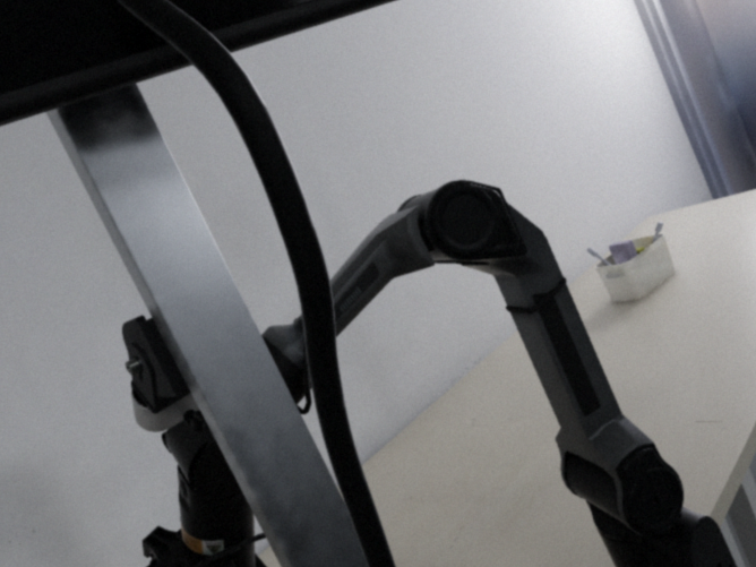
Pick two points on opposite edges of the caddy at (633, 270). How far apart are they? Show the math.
Physical span ≈ 19.1 cm
Edges: (604, 286), (669, 252)
Apparent span = √((669 - 604)² + (286 - 252)²) = 73 px
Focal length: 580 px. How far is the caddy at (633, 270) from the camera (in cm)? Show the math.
Depth = focal length × physical span / apparent span = 580 × 19.1 / 73 = 151.8 cm
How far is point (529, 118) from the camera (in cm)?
185.7
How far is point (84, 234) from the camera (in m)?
0.997
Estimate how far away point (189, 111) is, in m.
1.157
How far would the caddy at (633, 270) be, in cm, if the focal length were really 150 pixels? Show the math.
Depth = focal length × physical span / apparent span = 150 × 19.1 / 73 = 39.2 cm
